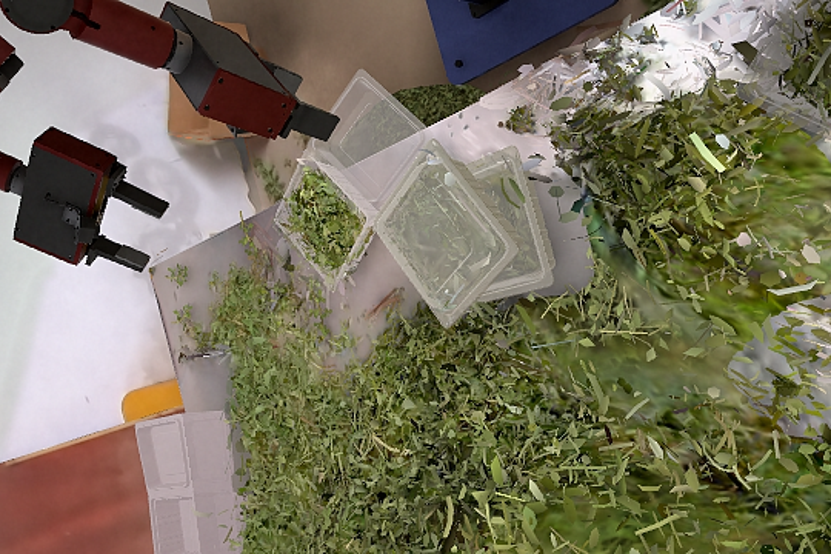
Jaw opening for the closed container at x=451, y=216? 10.1 cm
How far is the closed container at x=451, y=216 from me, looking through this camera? 60.3 cm
